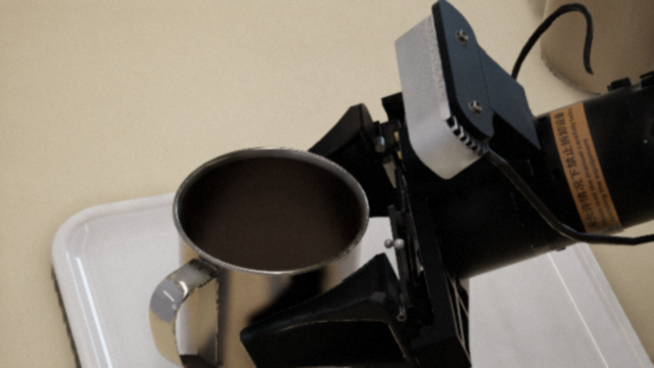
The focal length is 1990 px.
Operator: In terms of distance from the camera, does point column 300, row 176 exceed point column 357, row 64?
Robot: no
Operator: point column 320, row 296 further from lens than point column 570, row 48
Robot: no
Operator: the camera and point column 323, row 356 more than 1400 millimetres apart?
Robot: no
